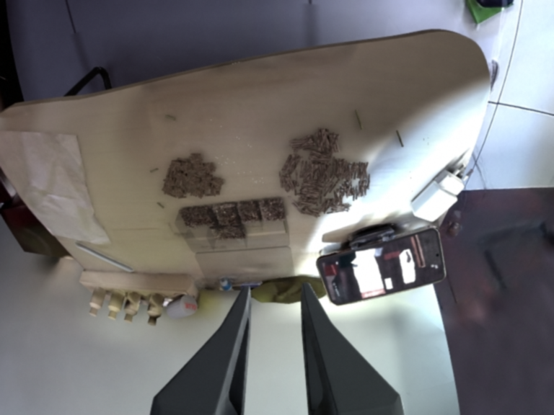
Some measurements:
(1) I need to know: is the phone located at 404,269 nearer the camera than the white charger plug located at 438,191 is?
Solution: No.
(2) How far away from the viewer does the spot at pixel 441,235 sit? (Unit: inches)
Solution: Roughly 19.3 in.
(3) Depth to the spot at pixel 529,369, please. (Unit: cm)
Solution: Roughly 27.4 cm.
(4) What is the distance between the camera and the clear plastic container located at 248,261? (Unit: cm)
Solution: Roughly 33.3 cm.
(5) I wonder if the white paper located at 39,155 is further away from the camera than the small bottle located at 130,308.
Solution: No.
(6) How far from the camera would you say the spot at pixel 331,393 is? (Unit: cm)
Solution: Roughly 6.2 cm.
